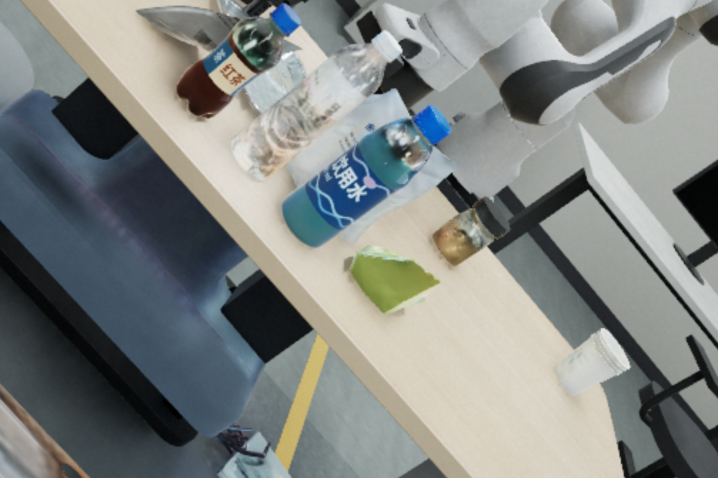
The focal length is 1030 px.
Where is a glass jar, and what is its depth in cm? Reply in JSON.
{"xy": [451, 244], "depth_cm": 151.2}
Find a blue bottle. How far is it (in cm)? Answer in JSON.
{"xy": [397, 160], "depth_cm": 109.2}
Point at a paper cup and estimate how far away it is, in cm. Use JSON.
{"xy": [588, 370], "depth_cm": 159.8}
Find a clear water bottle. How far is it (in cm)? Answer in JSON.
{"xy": [261, 163], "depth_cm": 112.9}
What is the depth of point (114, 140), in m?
1.947
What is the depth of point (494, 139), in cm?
182.6
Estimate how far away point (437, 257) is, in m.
1.515
